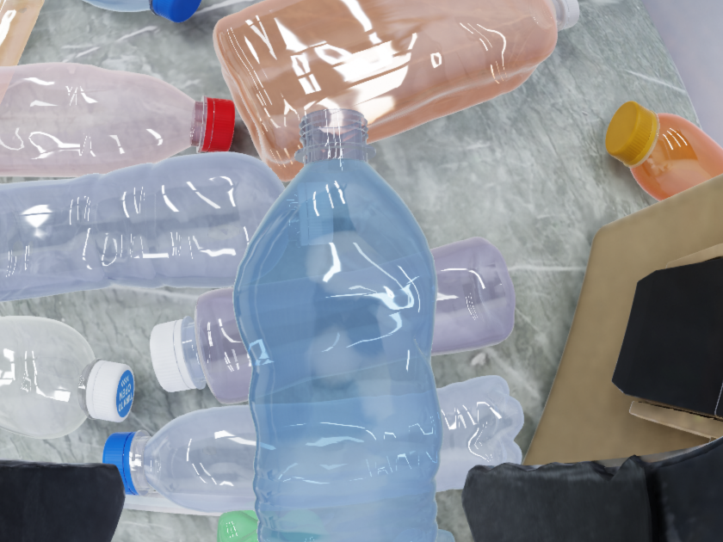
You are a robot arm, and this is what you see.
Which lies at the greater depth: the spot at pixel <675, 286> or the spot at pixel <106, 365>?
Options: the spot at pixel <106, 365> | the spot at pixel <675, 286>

the spot at pixel <106, 365>

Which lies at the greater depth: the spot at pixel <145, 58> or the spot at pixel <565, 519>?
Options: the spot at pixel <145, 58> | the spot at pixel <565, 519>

the spot at pixel <145, 58>

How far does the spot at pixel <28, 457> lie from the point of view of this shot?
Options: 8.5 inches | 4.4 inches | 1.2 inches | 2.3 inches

8.5 inches

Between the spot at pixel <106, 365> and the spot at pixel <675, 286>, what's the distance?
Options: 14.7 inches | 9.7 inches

9.7 inches

